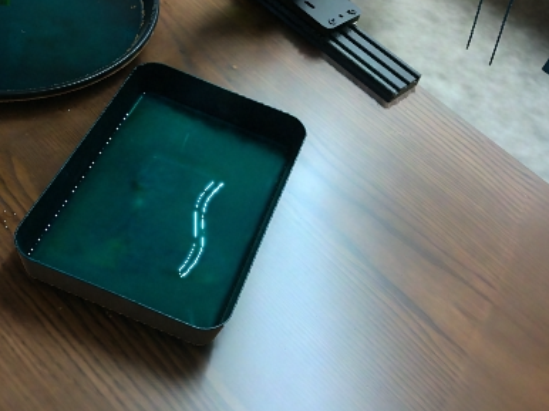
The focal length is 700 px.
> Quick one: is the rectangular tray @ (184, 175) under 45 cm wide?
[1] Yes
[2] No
[1] Yes
